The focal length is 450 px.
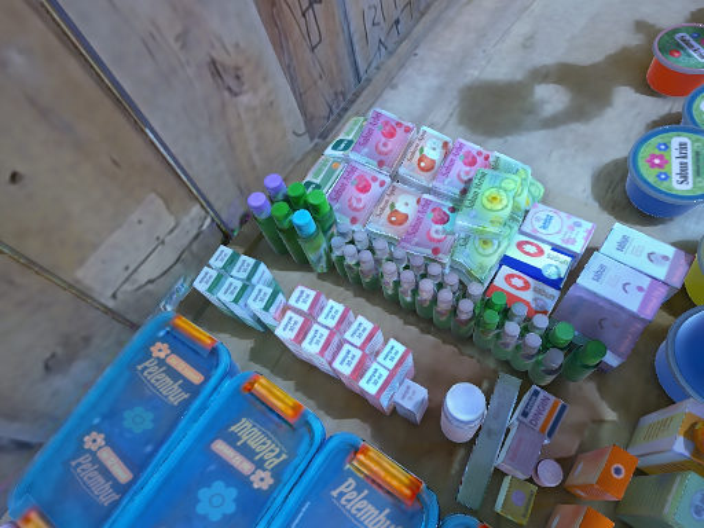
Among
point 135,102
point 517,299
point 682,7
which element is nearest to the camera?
point 135,102

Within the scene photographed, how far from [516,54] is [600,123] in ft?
0.634

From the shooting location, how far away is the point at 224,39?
19.56 inches

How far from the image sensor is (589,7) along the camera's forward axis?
0.780 metres

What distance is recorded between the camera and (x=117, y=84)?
0.432m

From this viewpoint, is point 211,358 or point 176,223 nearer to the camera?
point 211,358

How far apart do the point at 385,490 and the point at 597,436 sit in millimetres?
236

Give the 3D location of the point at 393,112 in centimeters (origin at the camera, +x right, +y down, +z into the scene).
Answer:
(6.9, -24.9, 74.0)

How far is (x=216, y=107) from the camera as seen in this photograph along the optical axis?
53.2 centimetres

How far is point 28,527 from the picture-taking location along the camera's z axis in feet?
1.500

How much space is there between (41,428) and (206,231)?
12.76 inches

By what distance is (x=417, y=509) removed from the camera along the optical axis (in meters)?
0.418

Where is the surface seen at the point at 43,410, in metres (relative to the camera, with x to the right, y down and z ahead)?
(-0.386, 0.183, 0.564)

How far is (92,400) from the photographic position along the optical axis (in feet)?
1.700

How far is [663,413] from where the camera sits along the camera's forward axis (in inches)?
16.78

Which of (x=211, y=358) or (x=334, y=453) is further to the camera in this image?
(x=211, y=358)

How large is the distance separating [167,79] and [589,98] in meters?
0.600
